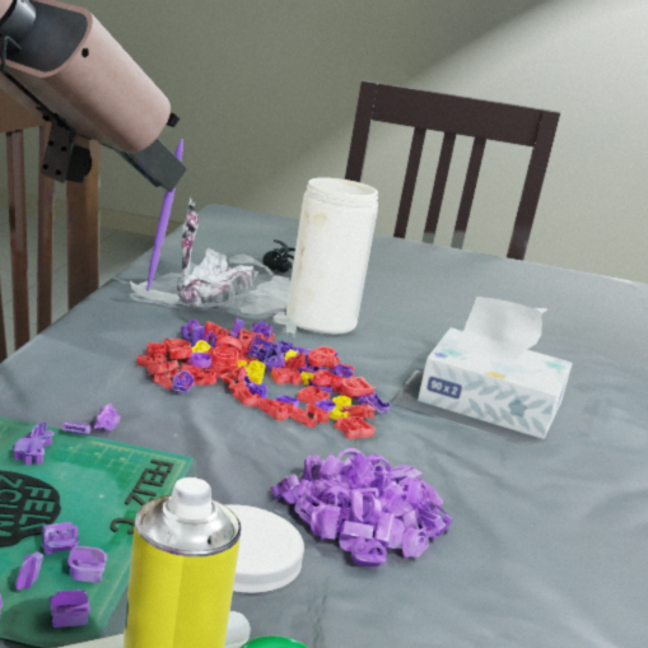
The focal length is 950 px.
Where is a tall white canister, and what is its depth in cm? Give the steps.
Location: (322, 266)
Opposite edges: (320, 333), (344, 179)
Apparent span = sqrt((344 - 320)^2 + (333 - 179)^2) = 156 px
Real span ≈ 21.3 cm
Depth = focal length * real span / apparent span = 950 * 21.3 / 156 = 129.7 cm
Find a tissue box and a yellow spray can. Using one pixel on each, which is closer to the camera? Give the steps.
Tissue box: at (528, 385), depth ≈ 106.1 cm
Yellow spray can: at (177, 623), depth ≈ 50.3 cm
Depths: 50.3 < 106.1
Closer to the camera: yellow spray can
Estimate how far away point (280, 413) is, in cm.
101.9
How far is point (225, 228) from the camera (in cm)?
171.4
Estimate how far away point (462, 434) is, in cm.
105.1
